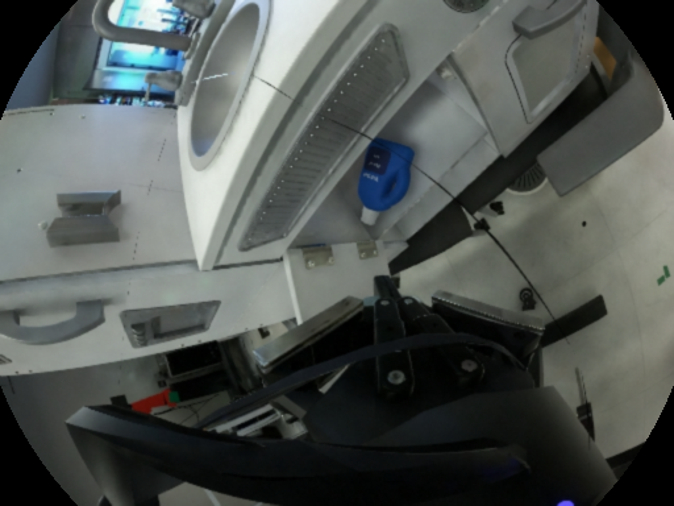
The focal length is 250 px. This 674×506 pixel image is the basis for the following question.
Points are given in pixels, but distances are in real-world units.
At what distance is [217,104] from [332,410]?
28.8cm

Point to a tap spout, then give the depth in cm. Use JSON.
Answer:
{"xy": [161, 37], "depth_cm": 14.9}

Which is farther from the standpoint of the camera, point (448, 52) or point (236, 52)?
point (236, 52)

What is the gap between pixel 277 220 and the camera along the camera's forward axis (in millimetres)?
192

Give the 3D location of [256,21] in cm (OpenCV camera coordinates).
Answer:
(-7.4, -21.1, 15.0)

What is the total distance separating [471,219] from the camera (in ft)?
2.673

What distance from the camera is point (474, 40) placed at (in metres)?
0.107

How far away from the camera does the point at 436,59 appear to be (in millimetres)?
118

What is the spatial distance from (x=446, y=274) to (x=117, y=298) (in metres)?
0.970

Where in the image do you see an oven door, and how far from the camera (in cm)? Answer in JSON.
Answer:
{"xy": [524, 58], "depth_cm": 14.3}

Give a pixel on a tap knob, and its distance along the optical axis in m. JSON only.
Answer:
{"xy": [155, 78], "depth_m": 0.187}

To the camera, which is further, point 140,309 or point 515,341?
point 140,309

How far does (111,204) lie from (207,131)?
12.2cm

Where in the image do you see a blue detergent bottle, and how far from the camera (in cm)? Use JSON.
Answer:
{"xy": [374, 187], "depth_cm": 33.8}

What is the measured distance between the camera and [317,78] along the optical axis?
0.104 meters

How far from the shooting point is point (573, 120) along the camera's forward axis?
0.258 meters

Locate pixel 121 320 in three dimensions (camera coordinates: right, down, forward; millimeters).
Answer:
(-220, 69, 181)

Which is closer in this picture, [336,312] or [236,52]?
[336,312]

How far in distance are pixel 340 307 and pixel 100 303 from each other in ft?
0.665

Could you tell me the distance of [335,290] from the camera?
0.293 meters

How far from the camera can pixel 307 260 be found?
0.270m
